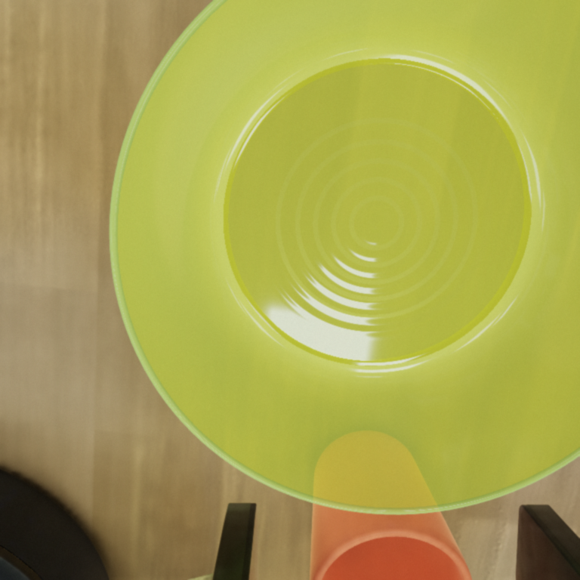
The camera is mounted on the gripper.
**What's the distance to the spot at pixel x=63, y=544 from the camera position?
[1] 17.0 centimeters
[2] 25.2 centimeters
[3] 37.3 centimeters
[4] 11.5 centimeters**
1

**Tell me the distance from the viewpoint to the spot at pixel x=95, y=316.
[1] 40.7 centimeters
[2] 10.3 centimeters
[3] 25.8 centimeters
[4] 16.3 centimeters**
4

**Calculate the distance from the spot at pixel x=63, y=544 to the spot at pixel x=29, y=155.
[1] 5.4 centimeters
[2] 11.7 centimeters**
2

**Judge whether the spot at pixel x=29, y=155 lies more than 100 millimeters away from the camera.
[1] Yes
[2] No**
1

